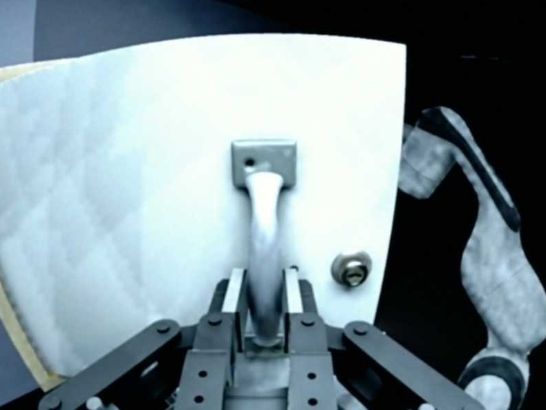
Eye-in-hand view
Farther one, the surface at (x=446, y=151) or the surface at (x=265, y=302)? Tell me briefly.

The surface at (x=446, y=151), I'd say.

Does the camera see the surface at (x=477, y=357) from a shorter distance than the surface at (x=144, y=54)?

No.

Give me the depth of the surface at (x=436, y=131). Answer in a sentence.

It's about 43.7 centimetres away.

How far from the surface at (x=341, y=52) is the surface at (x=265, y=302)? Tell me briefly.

Close to 11.8 centimetres.

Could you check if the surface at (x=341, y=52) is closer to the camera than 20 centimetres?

Yes.

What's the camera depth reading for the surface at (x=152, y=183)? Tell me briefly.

14.4 centimetres, roughly.

